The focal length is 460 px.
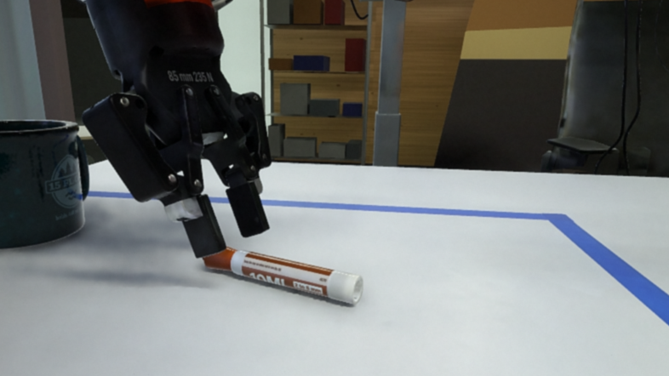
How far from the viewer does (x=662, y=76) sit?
154.2 cm

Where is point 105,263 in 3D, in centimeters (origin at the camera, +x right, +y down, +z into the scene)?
(-16.9, 5.6, 33.5)

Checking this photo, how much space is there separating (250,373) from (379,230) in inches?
9.15

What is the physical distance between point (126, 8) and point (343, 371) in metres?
0.232

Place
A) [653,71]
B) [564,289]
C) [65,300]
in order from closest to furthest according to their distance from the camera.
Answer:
[65,300]
[564,289]
[653,71]

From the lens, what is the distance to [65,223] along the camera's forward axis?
0.380 m

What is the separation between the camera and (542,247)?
396mm

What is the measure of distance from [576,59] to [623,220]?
127.4 cm

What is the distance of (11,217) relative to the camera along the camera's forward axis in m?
0.349

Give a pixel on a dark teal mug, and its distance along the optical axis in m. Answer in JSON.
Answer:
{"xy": [16, 202], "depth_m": 0.349}

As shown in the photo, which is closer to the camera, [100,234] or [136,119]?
[136,119]

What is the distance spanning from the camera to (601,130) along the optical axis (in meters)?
1.532

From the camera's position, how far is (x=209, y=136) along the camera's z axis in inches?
11.92

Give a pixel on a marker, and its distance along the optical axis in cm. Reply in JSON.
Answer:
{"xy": [340, 287], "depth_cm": 27.9}

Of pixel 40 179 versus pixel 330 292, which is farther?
pixel 40 179

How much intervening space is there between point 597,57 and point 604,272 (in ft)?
4.812

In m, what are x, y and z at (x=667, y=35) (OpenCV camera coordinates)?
(1.066, -0.487, 1.550)

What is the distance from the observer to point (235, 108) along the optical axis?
0.345 m

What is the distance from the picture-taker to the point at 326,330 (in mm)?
254
